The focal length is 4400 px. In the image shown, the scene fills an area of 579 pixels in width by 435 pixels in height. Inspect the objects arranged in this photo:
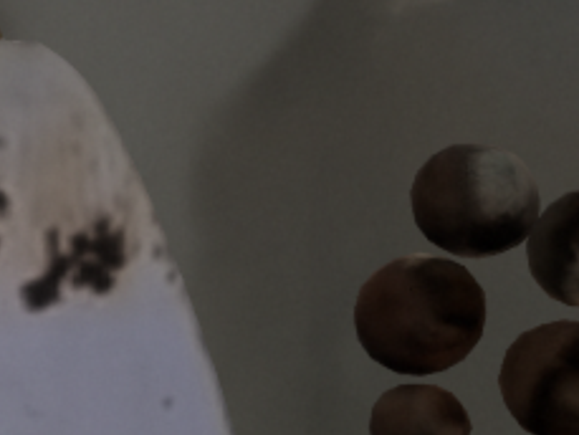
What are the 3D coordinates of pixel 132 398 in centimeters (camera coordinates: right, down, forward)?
(-2.8, 3.2, 78.9)

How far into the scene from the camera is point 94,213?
0.809 meters

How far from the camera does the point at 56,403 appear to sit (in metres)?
0.794

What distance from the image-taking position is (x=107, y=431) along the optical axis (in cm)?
78.8

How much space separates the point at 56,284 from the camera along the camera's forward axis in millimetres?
805

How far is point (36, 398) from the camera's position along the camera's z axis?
795 mm

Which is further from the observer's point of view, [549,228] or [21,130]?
[21,130]

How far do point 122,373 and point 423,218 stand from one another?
6.1cm

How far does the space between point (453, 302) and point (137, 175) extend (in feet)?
0.236

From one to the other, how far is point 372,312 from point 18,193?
0.268 feet

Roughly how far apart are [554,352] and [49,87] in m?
0.122

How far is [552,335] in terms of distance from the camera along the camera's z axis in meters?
0.761

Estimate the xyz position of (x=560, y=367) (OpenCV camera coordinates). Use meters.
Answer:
(0.047, 0.026, 0.756)

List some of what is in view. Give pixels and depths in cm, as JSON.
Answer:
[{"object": "clay pebble", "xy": [400, 299], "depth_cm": 76.9}]

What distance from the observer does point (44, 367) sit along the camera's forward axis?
79.8cm

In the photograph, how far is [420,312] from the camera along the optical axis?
30.19 inches
